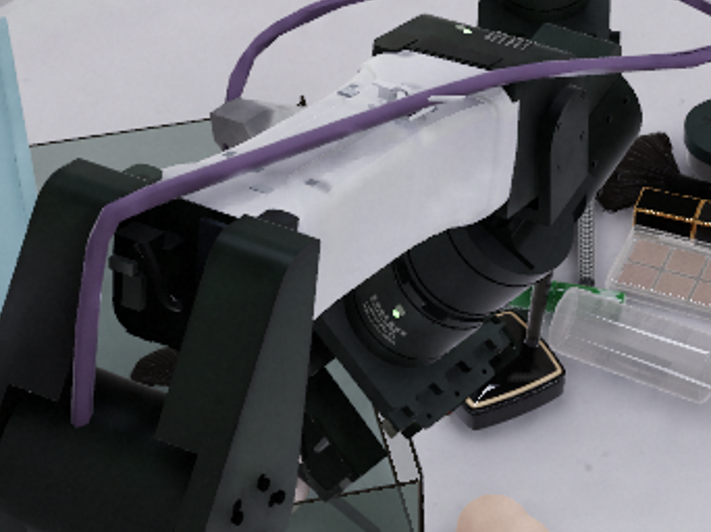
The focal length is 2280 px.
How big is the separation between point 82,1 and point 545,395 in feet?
1.655

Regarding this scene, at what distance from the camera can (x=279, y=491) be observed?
732 millimetres

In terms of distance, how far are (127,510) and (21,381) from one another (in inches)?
2.16

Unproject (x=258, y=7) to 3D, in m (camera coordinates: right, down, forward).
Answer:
(-0.067, -0.179, 1.601)

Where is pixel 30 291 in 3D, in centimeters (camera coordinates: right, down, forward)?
(-10.2, 0.8, 72.6)

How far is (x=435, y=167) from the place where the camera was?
0.827 metres

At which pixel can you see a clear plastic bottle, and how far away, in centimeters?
(610,329), 129.8 centimeters

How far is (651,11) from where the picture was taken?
5.199 feet

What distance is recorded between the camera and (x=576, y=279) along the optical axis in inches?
54.47

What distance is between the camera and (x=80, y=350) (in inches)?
28.02

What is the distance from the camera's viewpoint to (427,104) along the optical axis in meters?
0.813

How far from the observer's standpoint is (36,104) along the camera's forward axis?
1526 mm

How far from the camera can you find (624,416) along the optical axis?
1.296 m
